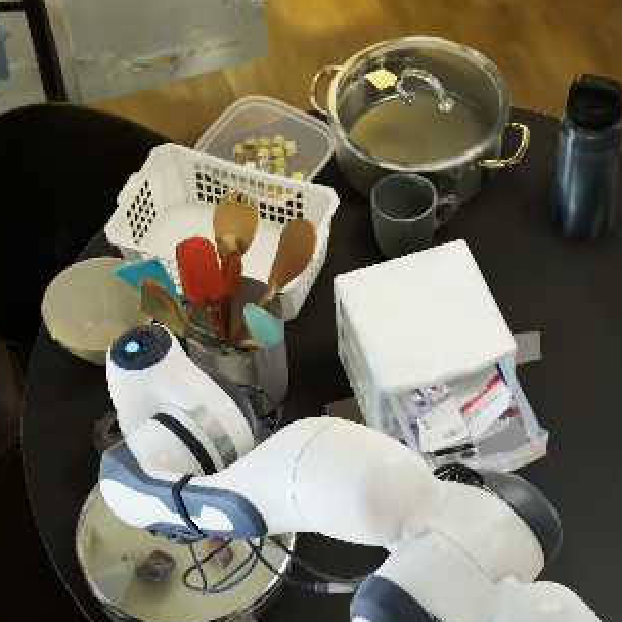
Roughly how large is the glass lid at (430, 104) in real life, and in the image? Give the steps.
Actual span ≈ 25.4 cm
Opposite edges: (327, 104), (508, 104)
Span in the image = 508 − 327 = 181 px
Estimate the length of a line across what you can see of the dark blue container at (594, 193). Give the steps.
Actual span ≈ 8.3 cm
Opposite edges: (556, 175), (617, 183)
Span in the image = √((617 − 556)² + (183 − 175)²) = 62 px
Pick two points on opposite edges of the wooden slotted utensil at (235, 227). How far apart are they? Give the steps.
Actual span ≈ 7.7 cm
Opposite edges: (235, 192), (235, 249)
Span in the image = 249 − 192 = 57 px
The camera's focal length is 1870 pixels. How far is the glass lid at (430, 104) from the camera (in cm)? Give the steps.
Depth = focal length × actual span / span in the image = 1870 × 25.4 / 181 = 262.4 cm
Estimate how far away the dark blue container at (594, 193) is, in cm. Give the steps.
Depth = focal length × actual span / span in the image = 1870 × 8.3 / 62 = 250.3 cm
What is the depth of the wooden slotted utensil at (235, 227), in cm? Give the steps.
Depth = focal length × actual span / span in the image = 1870 × 7.7 / 57 = 252.6 cm
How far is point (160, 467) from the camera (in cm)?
193.0
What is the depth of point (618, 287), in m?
2.567
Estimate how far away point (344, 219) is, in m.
2.677
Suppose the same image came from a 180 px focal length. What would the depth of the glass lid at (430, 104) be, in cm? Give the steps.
Depth = focal length × actual span / span in the image = 180 × 25.4 / 181 = 25.3 cm
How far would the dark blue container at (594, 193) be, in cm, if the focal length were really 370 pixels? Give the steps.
Depth = focal length × actual span / span in the image = 370 × 8.3 / 62 = 49.5 cm
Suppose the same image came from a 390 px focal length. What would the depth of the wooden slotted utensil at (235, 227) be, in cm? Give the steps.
Depth = focal length × actual span / span in the image = 390 × 7.7 / 57 = 52.7 cm
